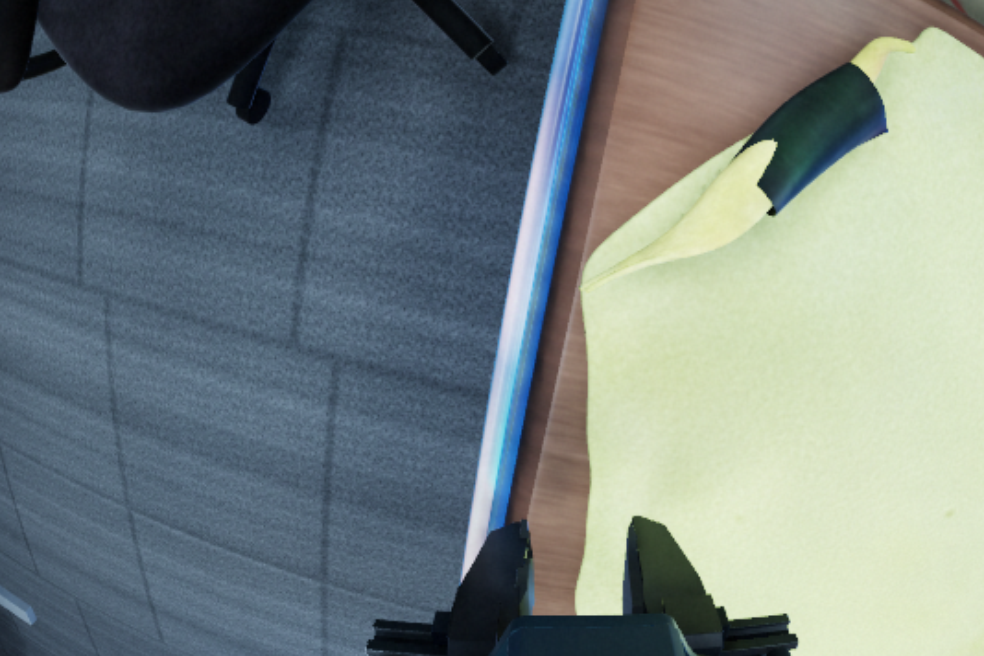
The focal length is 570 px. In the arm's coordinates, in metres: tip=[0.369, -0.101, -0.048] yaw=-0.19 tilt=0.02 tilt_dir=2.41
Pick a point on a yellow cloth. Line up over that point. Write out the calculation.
Yellow cloth: pixel (924, 382)
Going straight down, the gripper lands at: (576, 499)
Gap right in the image ≈ 0.115 m
Gap up in the image ≈ 0.042 m
Image right, in the arm's axes = (cos(yaw), sin(yaw)) = (cos(-0.19), sin(-0.19)) = (0.982, -0.189)
Image up, in the arm's axes = (-sin(yaw), cos(yaw)) = (0.189, 0.982)
Move = gap right × image right + gap up × image up = 0.115 × (0.982, -0.189) + 0.042 × (0.189, 0.982) = (0.121, 0.020) m
Target = tip + move = (0.369, -0.101) + (0.121, 0.020) = (0.490, -0.081) m
Distance to move = √(0.121² + 0.020²) = 0.123 m
Lined up before the move (within 0.02 m)? 0.123 ≥ 0.02, so no
